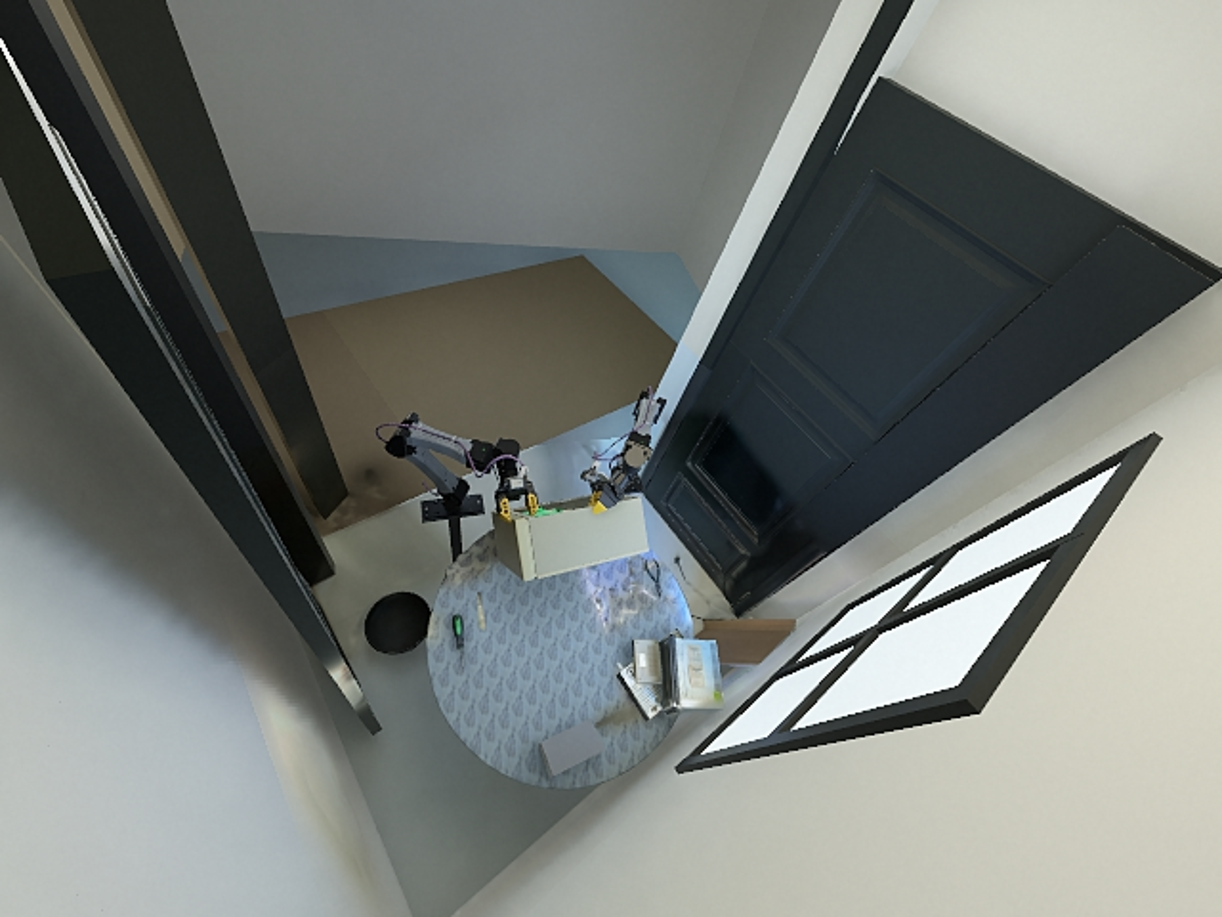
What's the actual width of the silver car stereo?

Somewhere near 0.17 m.

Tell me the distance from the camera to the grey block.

Close to 1.30 m.

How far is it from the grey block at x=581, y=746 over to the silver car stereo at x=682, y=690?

Roughly 0.32 m in a straight line.

